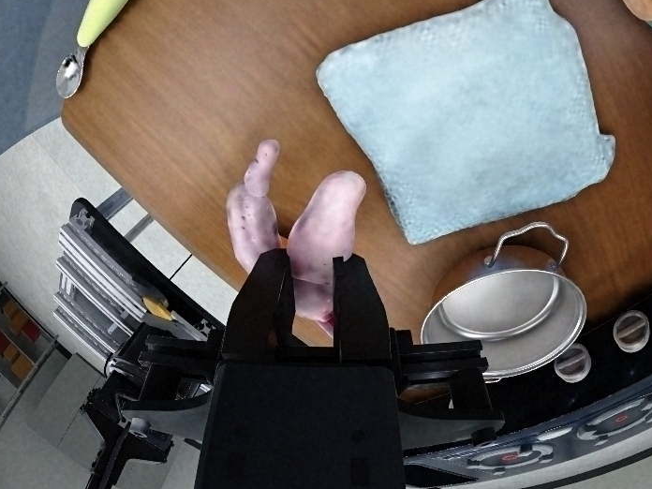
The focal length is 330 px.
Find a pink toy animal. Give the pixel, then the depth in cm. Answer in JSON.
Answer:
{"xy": [331, 199], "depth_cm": 9.9}

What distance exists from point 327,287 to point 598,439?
27.2 cm

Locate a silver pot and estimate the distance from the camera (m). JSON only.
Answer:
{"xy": [508, 321], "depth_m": 0.202}

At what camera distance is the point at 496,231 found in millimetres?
165

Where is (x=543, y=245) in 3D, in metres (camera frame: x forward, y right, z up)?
(0.161, 0.125, -0.002)

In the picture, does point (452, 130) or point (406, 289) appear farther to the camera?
point (406, 289)

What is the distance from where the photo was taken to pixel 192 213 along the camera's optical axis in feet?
0.692

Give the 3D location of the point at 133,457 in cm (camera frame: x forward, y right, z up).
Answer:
(23.8, -18.9, -20.9)

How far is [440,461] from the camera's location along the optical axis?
23.8 centimetres

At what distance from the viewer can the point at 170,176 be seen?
0.196 m

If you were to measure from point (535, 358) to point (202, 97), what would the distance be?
0.261 m

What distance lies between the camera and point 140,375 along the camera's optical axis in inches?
10.72

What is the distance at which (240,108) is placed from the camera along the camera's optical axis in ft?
0.516

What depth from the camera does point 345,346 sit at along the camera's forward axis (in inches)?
2.98

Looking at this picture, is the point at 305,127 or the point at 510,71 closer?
the point at 510,71

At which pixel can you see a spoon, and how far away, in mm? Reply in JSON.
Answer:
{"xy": [96, 18], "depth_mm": 119}

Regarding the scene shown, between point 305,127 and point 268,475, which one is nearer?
point 268,475

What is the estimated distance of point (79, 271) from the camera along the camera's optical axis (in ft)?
1.111

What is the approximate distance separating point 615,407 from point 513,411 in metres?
0.077

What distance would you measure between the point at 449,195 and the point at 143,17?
0.191 meters

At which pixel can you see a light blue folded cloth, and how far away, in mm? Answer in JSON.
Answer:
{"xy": [468, 81], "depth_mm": 116}
